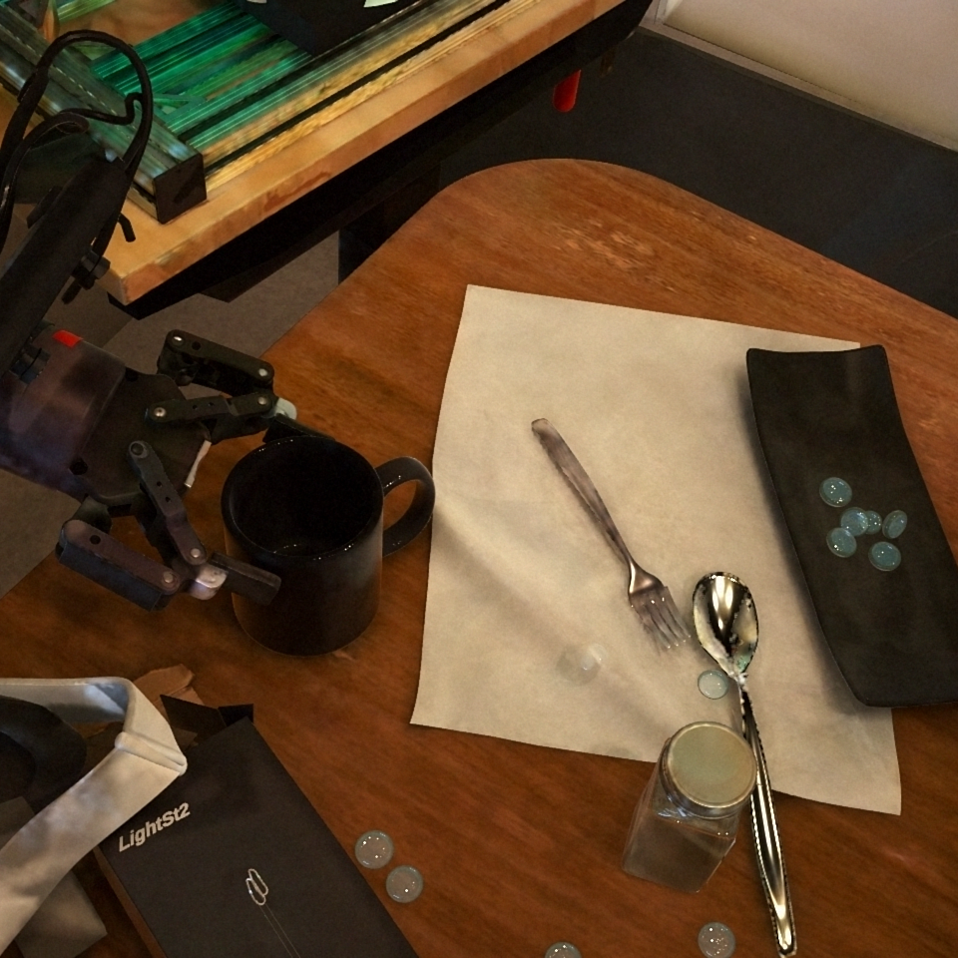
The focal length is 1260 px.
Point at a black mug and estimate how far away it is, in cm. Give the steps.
Position in the image: (329, 523)
Endpoints: (292, 656), (340, 443)
Size in pixels = √((340 - 292)² + (656 - 443)²) = 218 px
Physical size ≈ 12.1 cm
Depth = focal length × physical size / size in pixels = 1260 × 12.1 / 218 = 69.9 cm
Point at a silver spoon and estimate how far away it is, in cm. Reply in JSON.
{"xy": [715, 631], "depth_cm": 73.0}
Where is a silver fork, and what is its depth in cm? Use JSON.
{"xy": [653, 589], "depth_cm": 74.2}
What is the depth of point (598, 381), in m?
0.839
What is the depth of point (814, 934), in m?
0.634
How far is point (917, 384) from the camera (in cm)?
87.5
